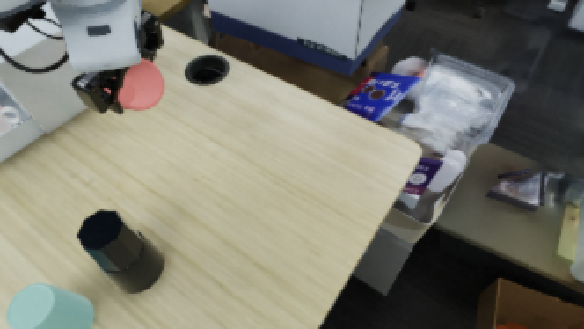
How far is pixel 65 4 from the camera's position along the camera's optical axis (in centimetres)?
35.7

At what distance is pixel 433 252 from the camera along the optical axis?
1.50 m

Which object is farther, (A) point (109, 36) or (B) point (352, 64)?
(B) point (352, 64)

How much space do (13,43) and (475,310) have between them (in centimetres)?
150.1

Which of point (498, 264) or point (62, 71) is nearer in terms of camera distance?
point (62, 71)

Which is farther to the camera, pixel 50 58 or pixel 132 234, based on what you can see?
pixel 50 58

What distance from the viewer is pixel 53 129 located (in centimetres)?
72.2

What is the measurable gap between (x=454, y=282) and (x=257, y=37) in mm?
1096

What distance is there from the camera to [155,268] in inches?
21.57

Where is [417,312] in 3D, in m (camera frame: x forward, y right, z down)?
(1.384, 0.437, 0.511)

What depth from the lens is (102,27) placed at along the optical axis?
0.37 m

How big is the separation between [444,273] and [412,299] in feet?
0.53

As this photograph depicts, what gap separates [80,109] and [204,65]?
264 millimetres

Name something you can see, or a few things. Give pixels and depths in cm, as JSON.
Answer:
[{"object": "black cup", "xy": [115, 240], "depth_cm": 45.8}, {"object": "teal cup", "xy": [57, 315], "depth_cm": 47.0}]

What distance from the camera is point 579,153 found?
5.671 feet

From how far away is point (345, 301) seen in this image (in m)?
1.41

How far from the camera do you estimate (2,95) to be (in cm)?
76.9

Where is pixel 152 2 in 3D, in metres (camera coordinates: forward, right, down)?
(1.244, -0.454, -0.527)
